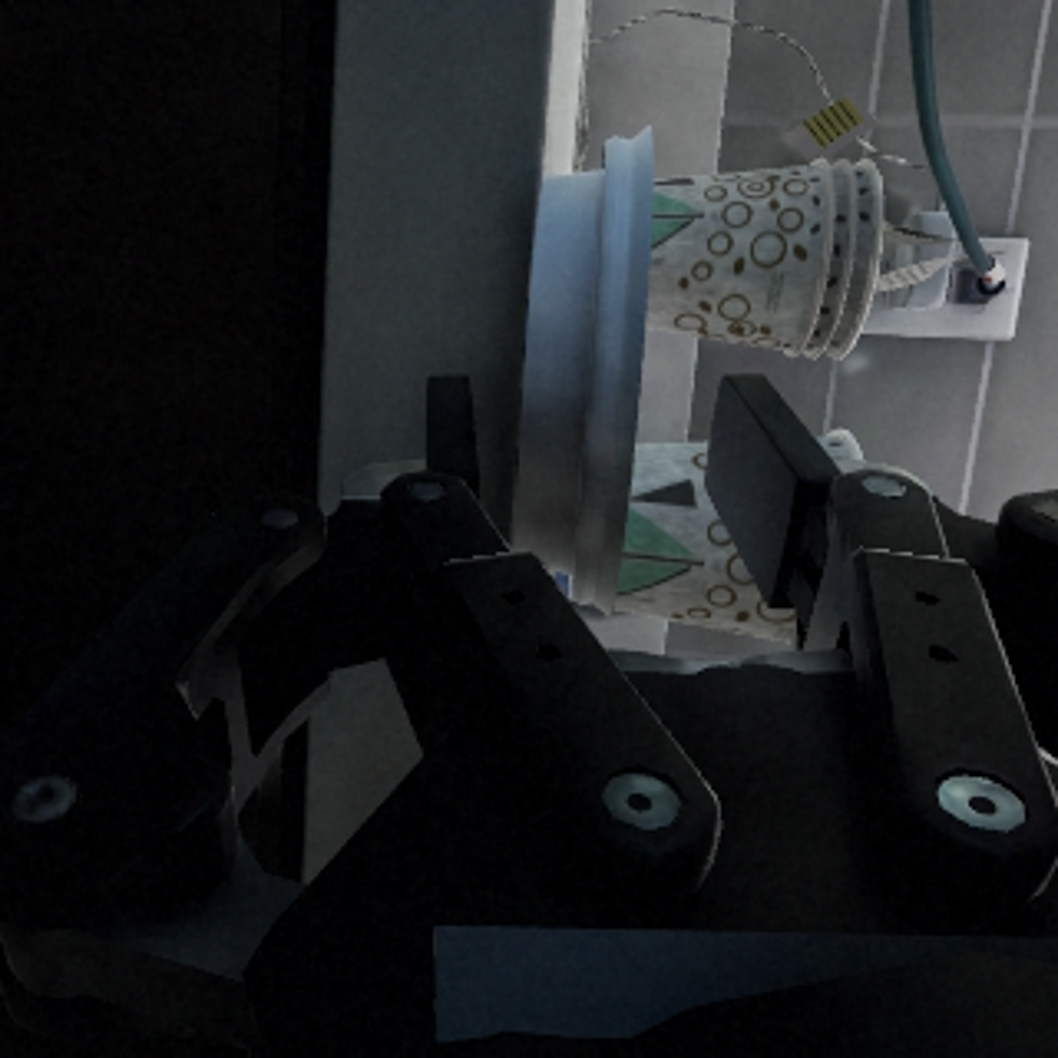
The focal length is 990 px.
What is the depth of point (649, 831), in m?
0.072
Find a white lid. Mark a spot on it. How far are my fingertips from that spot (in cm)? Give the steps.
Where the fingertips would meet: pixel (589, 426), depth ~ 16.9 cm
White lid: pixel (570, 371), depth ~ 16.0 cm
Ahead = object depth - fingertip depth = 16.0 - 16.9 = -0.9 cm
Right of the fingertips ~ -0.5 cm
Down from the fingertips ~ -0.8 cm
Total distance = sqrt(ahead**2 + right**2 + down**2) = sqrt((-0.9)**2 + (-0.5)**2 + (-0.8)**2) = 1.3 cm
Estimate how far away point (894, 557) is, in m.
0.102
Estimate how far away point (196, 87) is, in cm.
18.5
